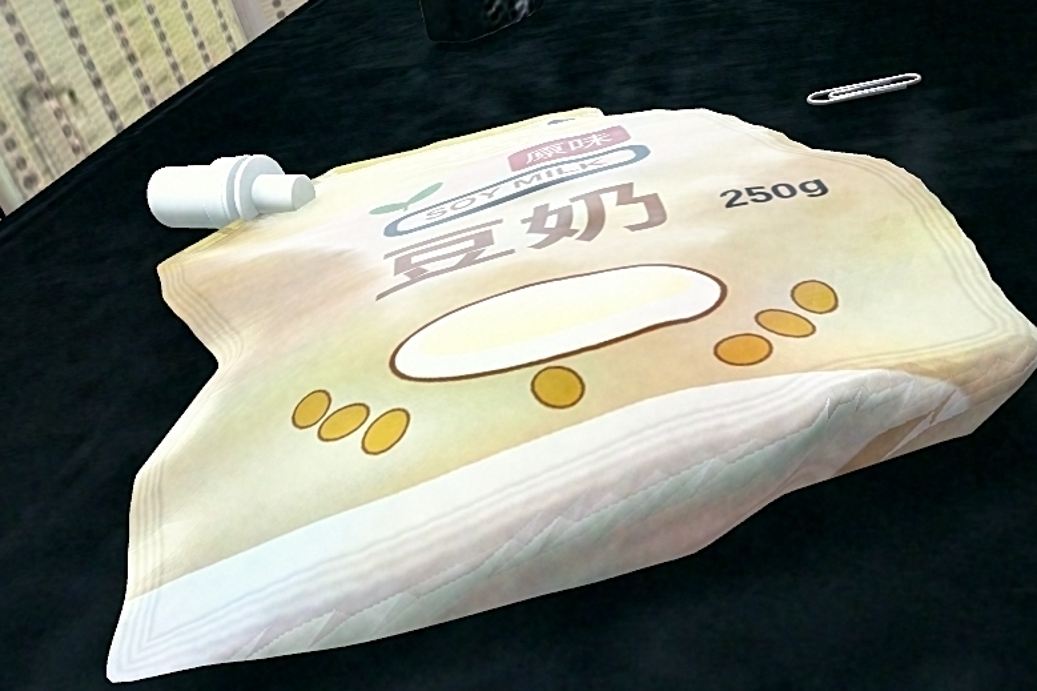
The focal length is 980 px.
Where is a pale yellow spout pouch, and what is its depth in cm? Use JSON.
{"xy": [543, 368], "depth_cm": 12.6}
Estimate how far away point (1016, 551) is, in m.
0.122
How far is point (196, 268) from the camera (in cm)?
22.2
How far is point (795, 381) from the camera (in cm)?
11.9
